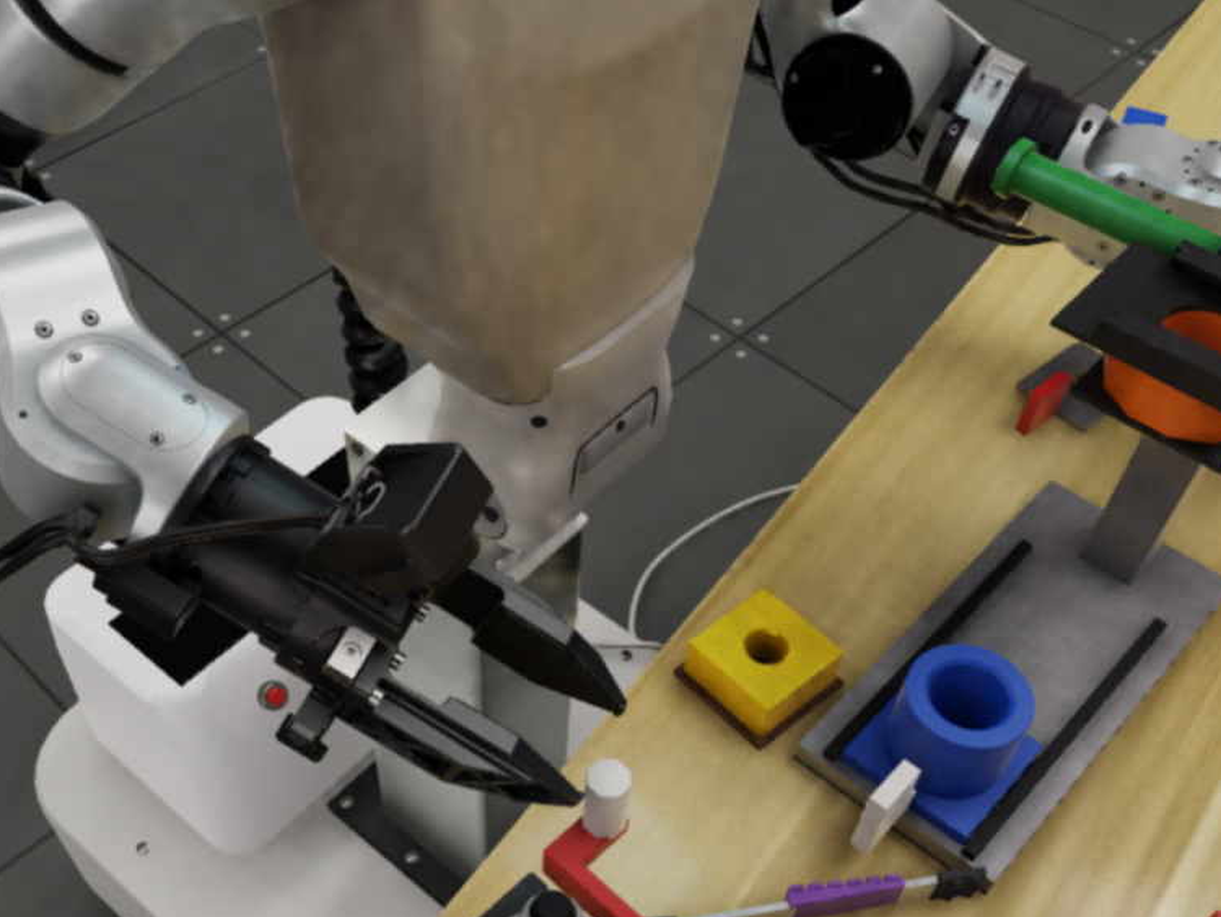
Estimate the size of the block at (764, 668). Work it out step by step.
Physical size ≈ 5.7 cm
Edges: (714, 624), (810, 709)
Size in pixels = √((810 - 714)² + (709 - 624)²) = 128 px
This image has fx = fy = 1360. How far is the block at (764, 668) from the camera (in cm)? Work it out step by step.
Depth = focal length · physical size / size in pixels = 1360 · 5.7 / 128 = 60.6 cm
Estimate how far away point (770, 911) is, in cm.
53.3
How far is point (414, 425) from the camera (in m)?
0.805
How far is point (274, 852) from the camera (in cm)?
117.2
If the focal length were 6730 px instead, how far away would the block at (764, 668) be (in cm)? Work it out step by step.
Depth = focal length · physical size / size in pixels = 6730 · 5.7 / 128 = 299.7 cm
